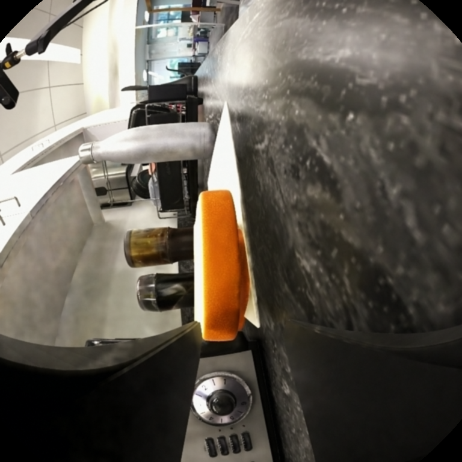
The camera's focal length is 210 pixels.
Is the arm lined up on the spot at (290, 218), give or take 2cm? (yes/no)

no

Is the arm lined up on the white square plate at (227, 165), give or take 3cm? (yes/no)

no

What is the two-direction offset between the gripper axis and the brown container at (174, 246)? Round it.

The alignment correction needed for the brown container at (174, 246) in the gripper's frame is 13cm to the left and 13cm down.

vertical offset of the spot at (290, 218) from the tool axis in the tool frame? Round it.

In the end effector's frame, the vertical correction needed to align with the spot at (290, 218) is 4cm up.

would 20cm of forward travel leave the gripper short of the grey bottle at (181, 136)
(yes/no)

yes

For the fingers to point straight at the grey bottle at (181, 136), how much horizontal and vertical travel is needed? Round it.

Lining the jaws up with the grey bottle at (181, 136) requires a translation of 9cm to the left and 9cm up.

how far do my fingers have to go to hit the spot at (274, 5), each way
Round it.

For the tool tip to get to the spot at (274, 5), move it 2cm to the right, 18cm up and 6cm forward.

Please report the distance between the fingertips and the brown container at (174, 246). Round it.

Distance from the claw tips to the brown container at (174, 246) is estimated at 36cm.

